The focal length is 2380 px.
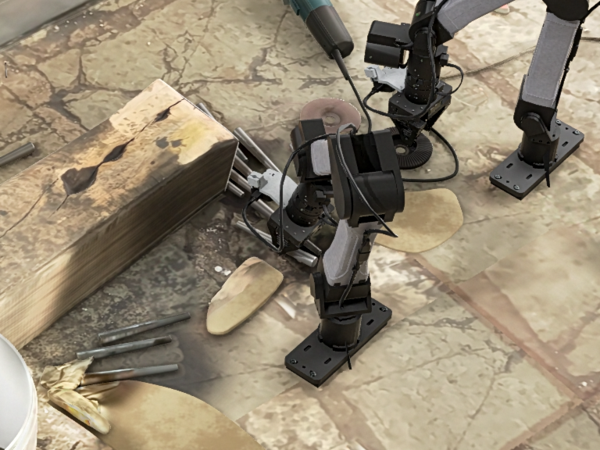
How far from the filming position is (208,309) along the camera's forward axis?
3.757 m

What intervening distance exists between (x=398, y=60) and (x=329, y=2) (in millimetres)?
353

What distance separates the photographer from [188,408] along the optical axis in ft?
11.893

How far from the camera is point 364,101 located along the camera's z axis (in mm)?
4012

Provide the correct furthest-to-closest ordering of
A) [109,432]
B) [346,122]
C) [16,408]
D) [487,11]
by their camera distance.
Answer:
[346,122] → [487,11] → [109,432] → [16,408]

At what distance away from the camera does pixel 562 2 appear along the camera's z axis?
3766 millimetres

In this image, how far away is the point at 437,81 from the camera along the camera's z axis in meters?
3.980

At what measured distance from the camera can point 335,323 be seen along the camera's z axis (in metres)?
3.665

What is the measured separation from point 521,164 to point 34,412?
1.225 meters

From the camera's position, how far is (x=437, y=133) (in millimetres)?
4105

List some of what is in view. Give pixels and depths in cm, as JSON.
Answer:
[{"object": "beige slab", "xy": [237, 301], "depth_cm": 376.7}, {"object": "brown wooden plank", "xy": [73, 189], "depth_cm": 376.7}, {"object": "angle grinder", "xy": [341, 47], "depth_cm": 420.4}, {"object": "metal pin", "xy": [130, 330], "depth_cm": 371.6}, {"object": "flat tan slab", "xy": [124, 408], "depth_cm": 361.6}]

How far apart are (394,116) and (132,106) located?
432mm

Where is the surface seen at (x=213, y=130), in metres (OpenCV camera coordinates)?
(-0.141, -0.155, 3.883)

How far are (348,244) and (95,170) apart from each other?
49.3 cm

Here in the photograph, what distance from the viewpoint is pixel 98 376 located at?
3.641m

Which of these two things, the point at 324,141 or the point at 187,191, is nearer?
the point at 324,141

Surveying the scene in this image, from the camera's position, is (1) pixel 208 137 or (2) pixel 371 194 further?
(1) pixel 208 137

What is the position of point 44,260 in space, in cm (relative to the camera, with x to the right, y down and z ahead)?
(-38.9, 5.4, 362.9)
